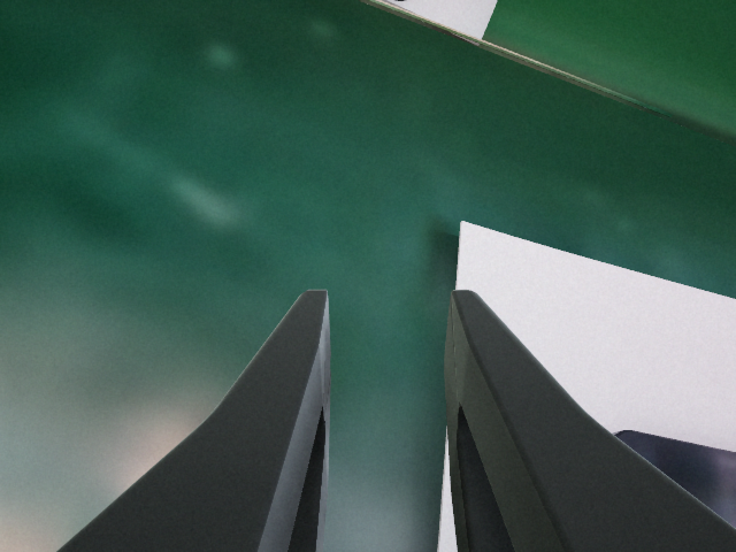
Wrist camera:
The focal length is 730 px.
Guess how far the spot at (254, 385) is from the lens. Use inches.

Approximately 2.6 in

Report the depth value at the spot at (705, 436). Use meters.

Approximately 0.189 m

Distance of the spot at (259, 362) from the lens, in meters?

Approximately 0.071 m

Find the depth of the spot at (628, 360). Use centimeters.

Approximately 19.0 cm

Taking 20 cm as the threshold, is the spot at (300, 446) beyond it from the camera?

No

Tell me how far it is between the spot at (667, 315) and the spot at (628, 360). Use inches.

Approximately 0.8 in

